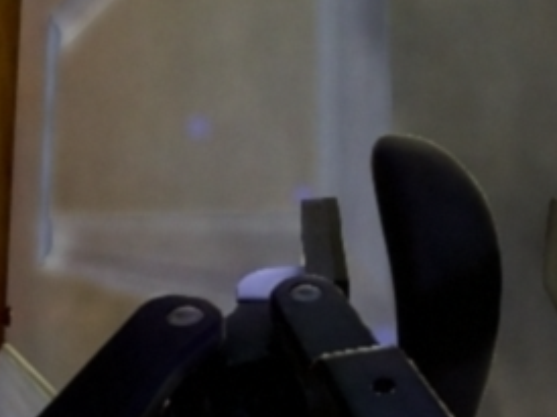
In the gripper frame, how far must I translate up or down so I'm aligned with the spot at (492, 53) (inches)?
1.2 up
Tell me the horizontal and vertical moves to align the end effector with the spot at (509, 326). I need it in inches.
0.9 right; 1.3 down
How far left/right must the TCP travel to sit in line with the spot at (492, 53) (inches)?
0.8 right
Along the line the hand is pointing, how far ahead of the fingertips does the spot at (509, 326) lie (inches)? Digits only.
0.7
What is the forward (approach-axis) distance from the jaw tips to the spot at (492, 53) (inches)? Digits only.
1.9
